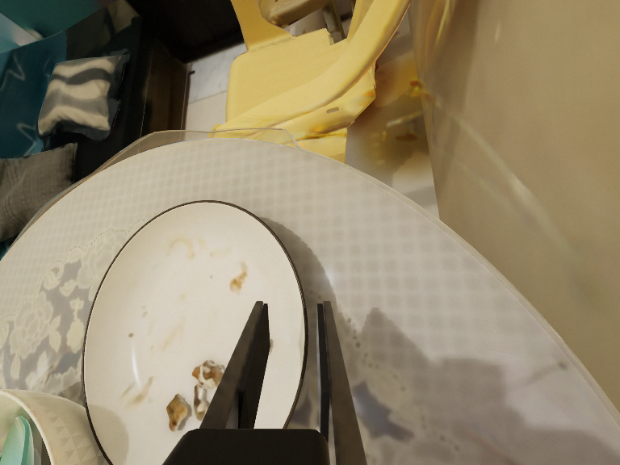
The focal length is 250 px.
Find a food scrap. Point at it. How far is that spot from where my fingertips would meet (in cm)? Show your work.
Where the fingertips would meet: pixel (293, 325), depth ≈ 13.9 cm
Food scrap: pixel (203, 375), depth ≈ 19.4 cm
Forward = object depth - fingertip depth = 19.4 - 13.9 = 5.5 cm
Right of the fingertips ≈ -7.3 cm
Down from the fingertips ≈ 6.0 cm
Total distance = sqrt(forward^2 + right^2 + down^2) = sqrt(5.5^2 + (-7.3)^2 + 6.0^2) = 10.9 cm
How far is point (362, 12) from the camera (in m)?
0.593
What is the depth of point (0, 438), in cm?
23.7
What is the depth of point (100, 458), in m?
0.183
